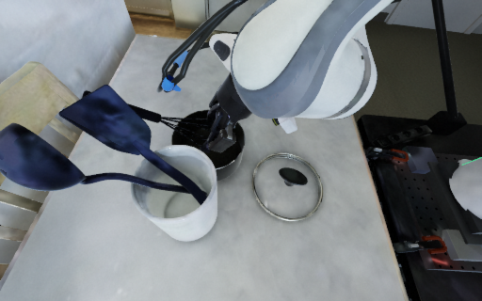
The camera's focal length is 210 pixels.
Input: For a two-finger grasp, how wide is the glass lid?
Output: 17.0 cm
Input: Estimate the camera's range to the dark spatula.
Output: 25.7 cm
Input: Report the point-to-point distance between the glass lid at 294,188 and the dark ladle at 22,148.
Output: 43.7 cm
